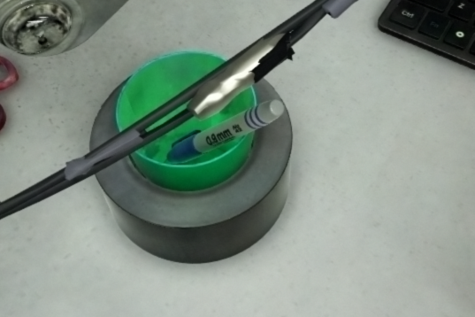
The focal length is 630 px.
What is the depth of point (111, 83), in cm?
45.9
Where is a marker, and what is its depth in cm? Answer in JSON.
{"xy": [254, 115], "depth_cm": 29.7}
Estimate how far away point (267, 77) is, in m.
0.450
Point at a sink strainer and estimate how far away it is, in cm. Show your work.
Position in the image: (46, 22)
Edges: (2, 39), (69, 16)
Size in pixels = sqrt((69 - 2)^2 + (39 - 16)^2) = 71 px
Real size ≈ 7.9 cm
Depth = focal length * real size / size in pixels = 630 * 7.9 / 71 = 70.1 cm
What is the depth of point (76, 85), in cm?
46.1
